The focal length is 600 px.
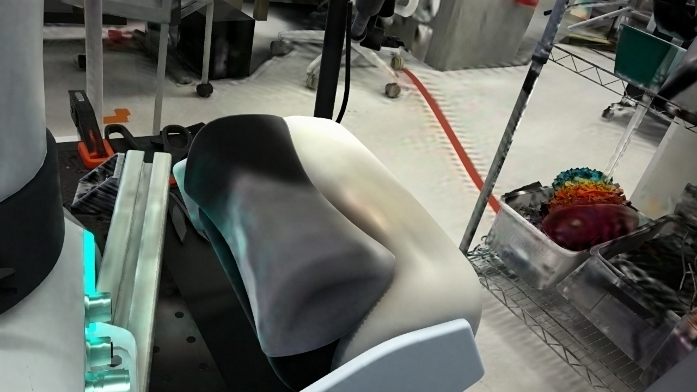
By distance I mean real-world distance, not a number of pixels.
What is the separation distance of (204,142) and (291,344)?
133mm

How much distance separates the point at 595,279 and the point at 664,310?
0.159m

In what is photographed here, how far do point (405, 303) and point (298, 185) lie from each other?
85 mm

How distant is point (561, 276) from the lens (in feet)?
5.005

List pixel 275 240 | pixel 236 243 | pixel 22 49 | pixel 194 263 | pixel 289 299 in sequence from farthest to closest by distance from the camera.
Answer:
pixel 194 263 → pixel 236 243 → pixel 275 240 → pixel 289 299 → pixel 22 49

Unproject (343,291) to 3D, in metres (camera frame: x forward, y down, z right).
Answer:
(0.263, 0.042, -0.002)

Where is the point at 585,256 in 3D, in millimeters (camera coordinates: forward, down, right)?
(1522, 154, 606)

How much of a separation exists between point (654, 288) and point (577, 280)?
184 mm

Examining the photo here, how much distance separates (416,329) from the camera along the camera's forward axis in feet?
0.910

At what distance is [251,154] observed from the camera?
32.6cm

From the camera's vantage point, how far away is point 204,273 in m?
0.497

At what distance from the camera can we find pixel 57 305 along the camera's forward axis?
23.9 centimetres

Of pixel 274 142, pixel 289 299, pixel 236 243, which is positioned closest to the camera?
pixel 289 299

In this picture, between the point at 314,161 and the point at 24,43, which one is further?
the point at 314,161

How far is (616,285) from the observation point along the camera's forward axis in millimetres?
1412

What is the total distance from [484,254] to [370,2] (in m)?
1.155

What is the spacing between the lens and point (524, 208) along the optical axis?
1.638 meters

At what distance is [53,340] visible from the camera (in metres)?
0.229

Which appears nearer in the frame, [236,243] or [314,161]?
[236,243]

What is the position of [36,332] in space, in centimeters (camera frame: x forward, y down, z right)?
(22.3, 5.1, -11.7)

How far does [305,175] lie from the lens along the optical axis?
1.066ft

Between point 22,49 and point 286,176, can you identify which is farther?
point 286,176

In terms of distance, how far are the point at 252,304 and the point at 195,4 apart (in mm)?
1867
